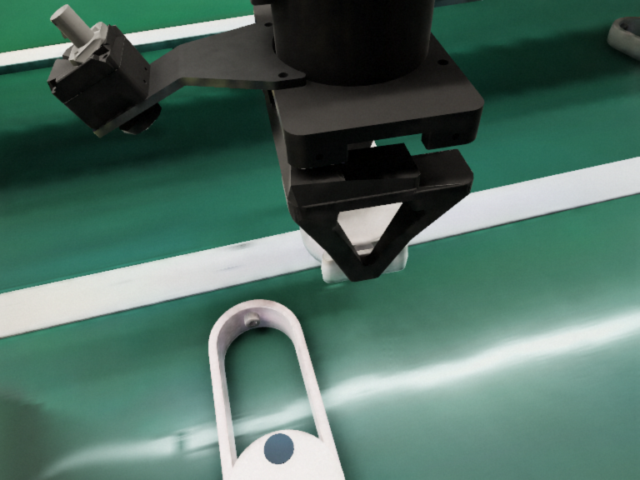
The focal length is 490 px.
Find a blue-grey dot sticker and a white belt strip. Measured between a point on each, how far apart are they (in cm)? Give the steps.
Blue-grey dot sticker: pixel (280, 452), depth: about 22.5 cm
White belt strip: pixel (81, 298), depth: about 32.4 cm
Offset across the image: about 15.0 cm
Depth offset = 32.4 - 22.5 = 9.9 cm
Straight-line distance = sqrt(offset across the image^2 + depth offset^2) = sqrt(15.0^2 + 9.9^2) = 18.0 cm
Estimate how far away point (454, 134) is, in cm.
16.3
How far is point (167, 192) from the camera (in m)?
0.414
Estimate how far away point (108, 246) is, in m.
0.372
